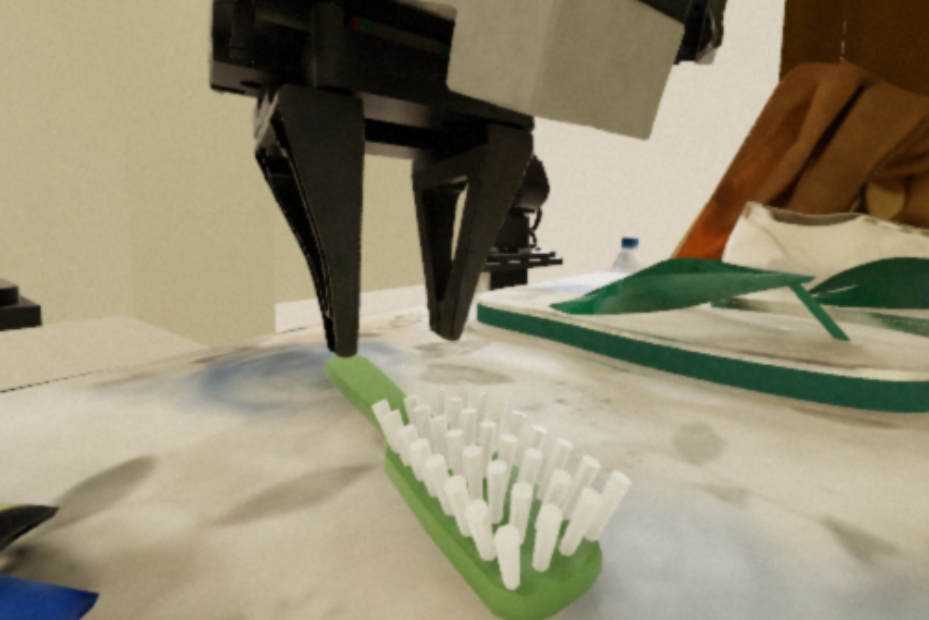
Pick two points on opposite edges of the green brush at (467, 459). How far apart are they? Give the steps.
True size ≈ 3.4 cm
Endpoints: (424, 531), (503, 401)
Size in the image = √((503 - 424)² + (531 - 401)²) = 152 px
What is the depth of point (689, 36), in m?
0.466
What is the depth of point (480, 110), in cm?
13.2
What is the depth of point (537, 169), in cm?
67.2
